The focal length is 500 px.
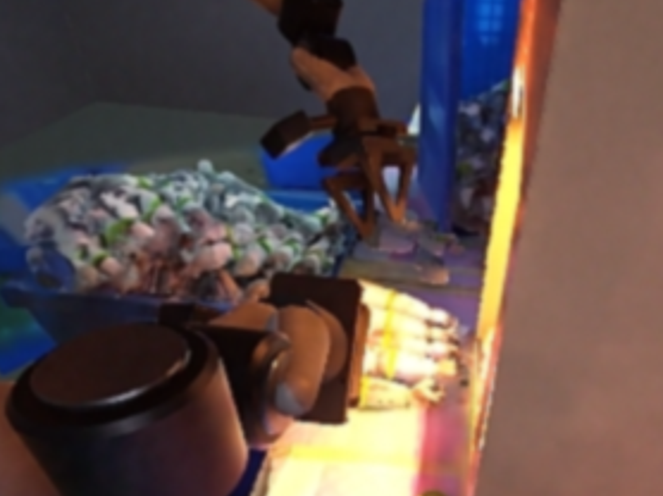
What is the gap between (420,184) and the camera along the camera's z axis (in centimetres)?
103.2

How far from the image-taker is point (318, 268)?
2.951ft

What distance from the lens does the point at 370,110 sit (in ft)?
1.957

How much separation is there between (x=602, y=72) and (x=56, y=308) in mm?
841

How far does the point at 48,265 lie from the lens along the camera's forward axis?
0.815 meters

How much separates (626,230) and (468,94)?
836mm

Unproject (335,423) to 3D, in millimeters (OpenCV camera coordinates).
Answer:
(4, 119, 333)

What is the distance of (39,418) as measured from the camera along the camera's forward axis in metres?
0.170

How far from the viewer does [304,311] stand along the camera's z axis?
0.974 ft

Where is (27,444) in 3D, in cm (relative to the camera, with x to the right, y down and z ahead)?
(-9.0, 6.3, 17.3)

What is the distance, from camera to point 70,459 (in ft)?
0.546

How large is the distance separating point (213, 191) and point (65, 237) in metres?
0.245

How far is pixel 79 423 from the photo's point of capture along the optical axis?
0.544 ft

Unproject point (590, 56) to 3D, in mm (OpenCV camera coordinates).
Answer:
(97, -70, 187)

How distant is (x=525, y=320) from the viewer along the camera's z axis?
246 mm

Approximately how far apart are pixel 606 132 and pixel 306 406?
17.9cm
